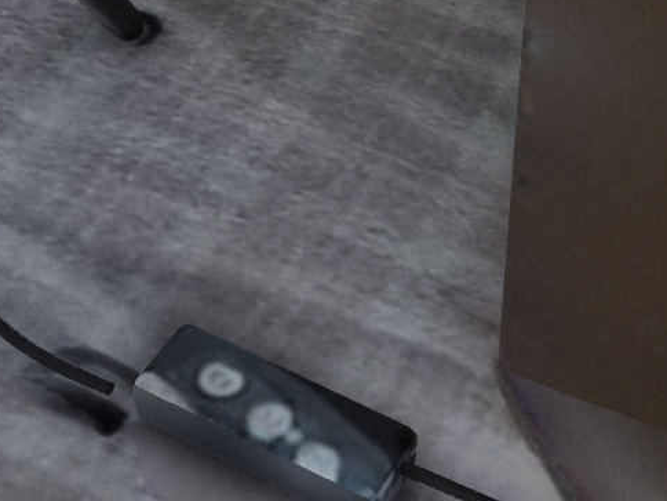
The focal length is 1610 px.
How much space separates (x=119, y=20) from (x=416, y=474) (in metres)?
0.146

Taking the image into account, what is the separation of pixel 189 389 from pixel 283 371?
0.018 metres

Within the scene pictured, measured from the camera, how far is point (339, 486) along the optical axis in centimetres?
30.1

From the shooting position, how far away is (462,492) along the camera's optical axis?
0.301 meters

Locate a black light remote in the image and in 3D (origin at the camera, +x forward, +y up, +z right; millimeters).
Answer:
(240,425), at (308, -33, -18)

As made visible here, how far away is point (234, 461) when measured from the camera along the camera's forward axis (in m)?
0.313

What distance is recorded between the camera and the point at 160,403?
1.028ft

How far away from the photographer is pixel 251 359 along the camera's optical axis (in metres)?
0.319

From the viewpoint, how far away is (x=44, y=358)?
0.324 meters

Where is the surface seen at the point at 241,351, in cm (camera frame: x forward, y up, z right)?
(32.1, -2.0, -1.8)

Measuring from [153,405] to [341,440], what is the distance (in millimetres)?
37

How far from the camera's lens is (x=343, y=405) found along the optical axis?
31.2 centimetres

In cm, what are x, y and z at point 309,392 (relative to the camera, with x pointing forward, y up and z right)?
(31.4, -2.7, -0.5)

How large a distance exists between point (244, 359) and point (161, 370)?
0.63 inches

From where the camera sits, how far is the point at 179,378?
0.315 meters
